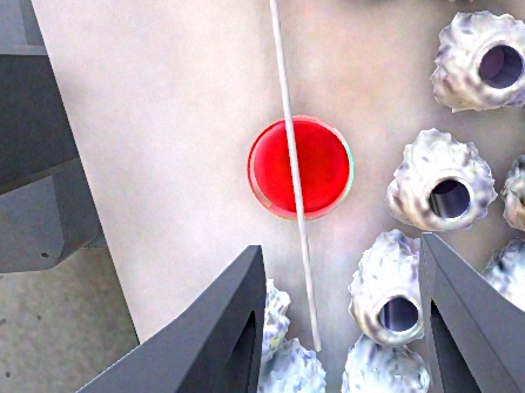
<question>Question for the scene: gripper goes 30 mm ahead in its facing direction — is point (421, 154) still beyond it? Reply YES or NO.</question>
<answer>YES</answer>
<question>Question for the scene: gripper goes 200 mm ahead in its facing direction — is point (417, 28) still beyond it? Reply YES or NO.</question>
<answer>NO</answer>
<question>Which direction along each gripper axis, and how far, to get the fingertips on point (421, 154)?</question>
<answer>30 mm to the right; 10 mm down; 65 mm forward</answer>
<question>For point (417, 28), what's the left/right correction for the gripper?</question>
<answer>32 mm to the right</answer>
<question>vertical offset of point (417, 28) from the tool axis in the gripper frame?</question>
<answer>23 mm up</answer>
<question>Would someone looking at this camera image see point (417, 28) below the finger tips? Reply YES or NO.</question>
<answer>NO</answer>
